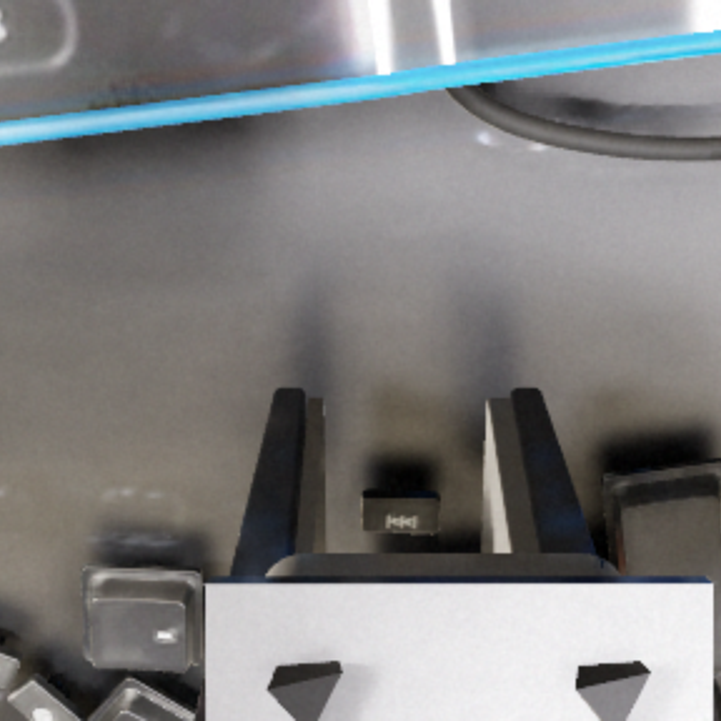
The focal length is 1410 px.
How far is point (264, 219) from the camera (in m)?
0.192
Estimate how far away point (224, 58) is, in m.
0.155
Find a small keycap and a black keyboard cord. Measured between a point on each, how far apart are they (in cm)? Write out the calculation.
Small keycap: pixel (376, 516), depth ≈ 20.5 cm
Black keyboard cord: pixel (474, 93), depth ≈ 16.9 cm
Offset across the image ≈ 5.6 cm
Depth offset = 20.5 − 16.9 = 3.6 cm
Distance = √(offset across the image² + depth offset²) = √(5.6² + 3.6²) = 6.7 cm
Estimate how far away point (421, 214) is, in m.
0.191
